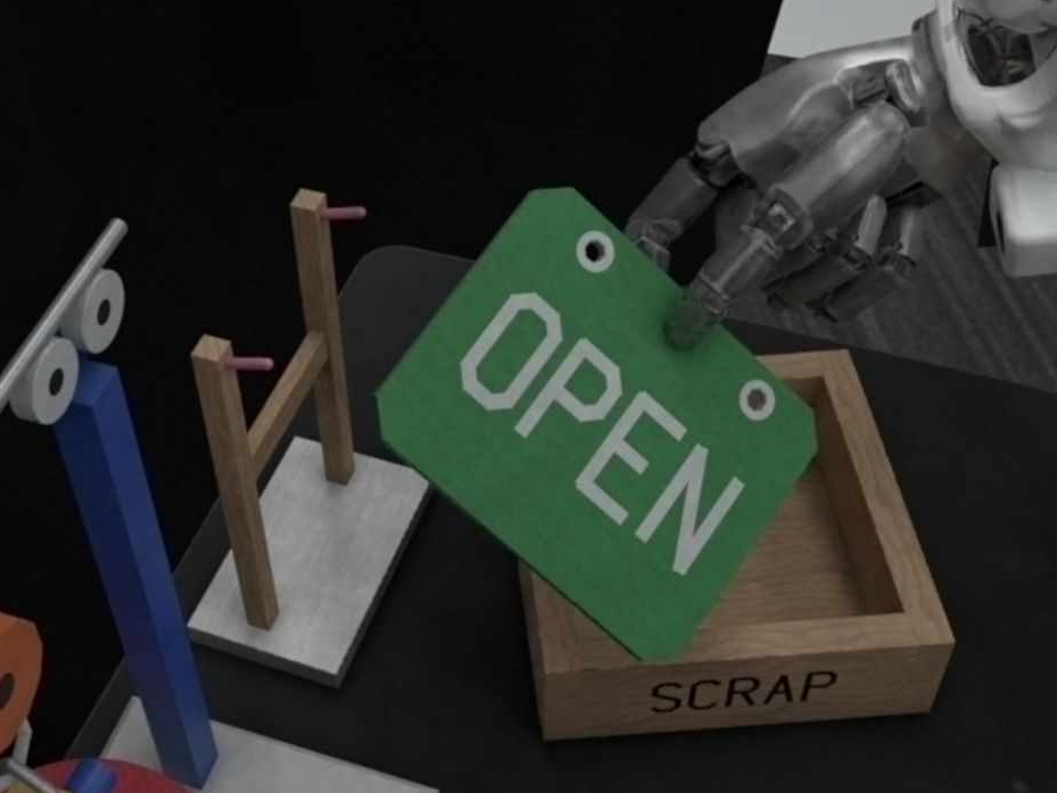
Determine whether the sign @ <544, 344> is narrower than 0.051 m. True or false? false
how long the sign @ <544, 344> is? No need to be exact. 0.17 m
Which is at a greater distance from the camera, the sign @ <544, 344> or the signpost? the signpost
